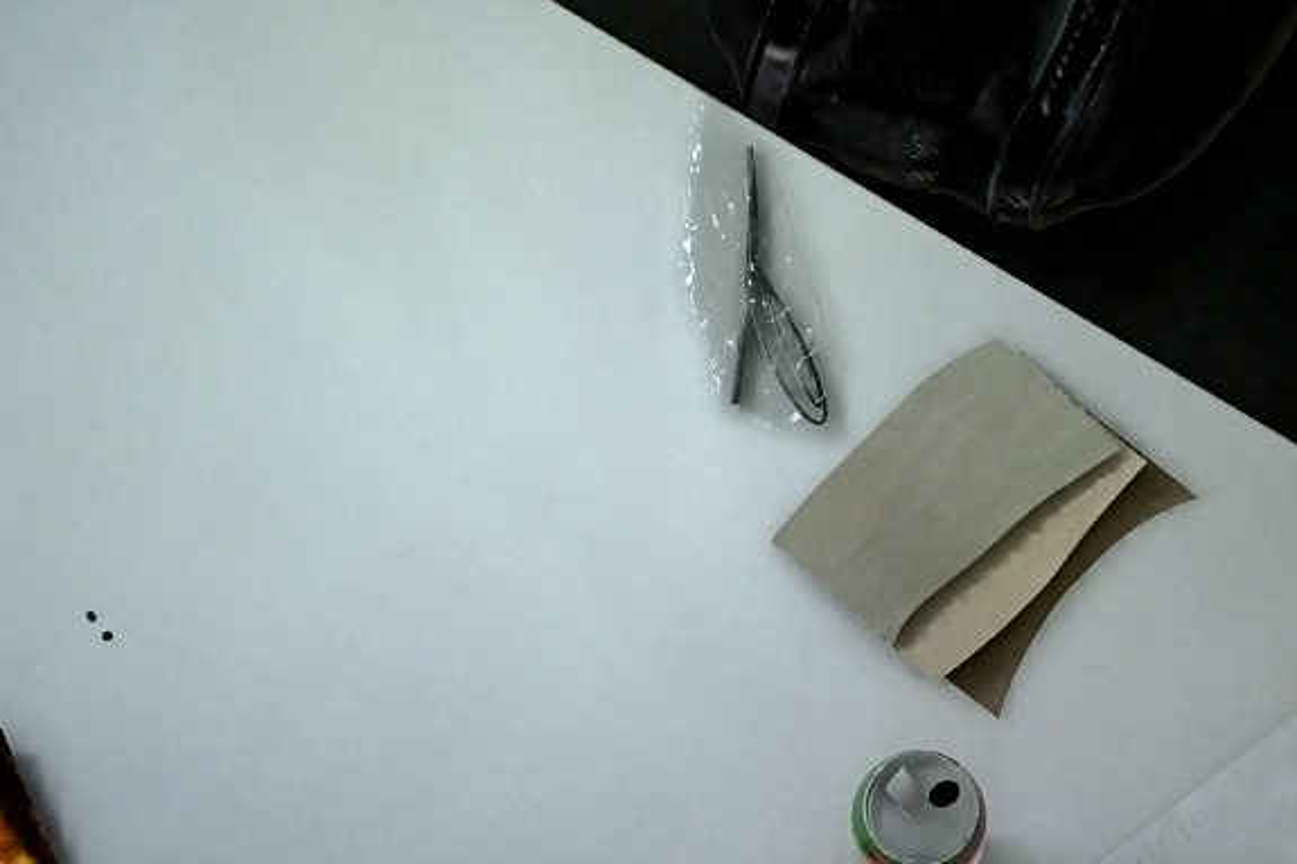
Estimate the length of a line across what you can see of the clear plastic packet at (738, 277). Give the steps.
Physical size: about 6.9 cm
Endpoints: (683, 295), (805, 257)
Size in pixels = sqrt((805 - 683)^2 + (295 - 257)^2) = 128 px
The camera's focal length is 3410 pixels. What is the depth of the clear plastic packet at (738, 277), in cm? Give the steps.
Depth = focal length * physical size / size in pixels = 3410 * 6.9 / 128 = 183.8 cm
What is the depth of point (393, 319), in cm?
183.1
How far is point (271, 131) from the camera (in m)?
1.870
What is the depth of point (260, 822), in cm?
172.7
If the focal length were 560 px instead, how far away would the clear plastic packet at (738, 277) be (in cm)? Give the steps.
Depth = focal length * physical size / size in pixels = 560 * 6.9 / 128 = 30.2 cm
